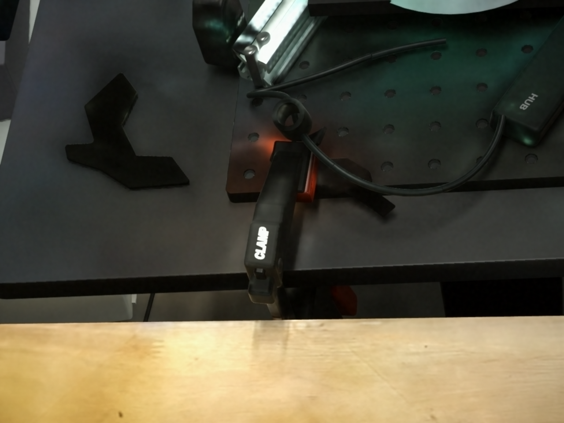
1. Does the camera see pixel 187,302 at a greater distance than pixel 350,82? Answer yes or no.
yes
2. Does the camera see pixel 251,235 at a greater distance than pixel 426,304? Answer yes or no.
no
3. Does the camera see pixel 260,174 at a greater distance than pixel 31,20? Answer yes or no.
no
4. Is pixel 552,31 less than 100 cm away from where the picture was taken? Answer yes or no.
yes
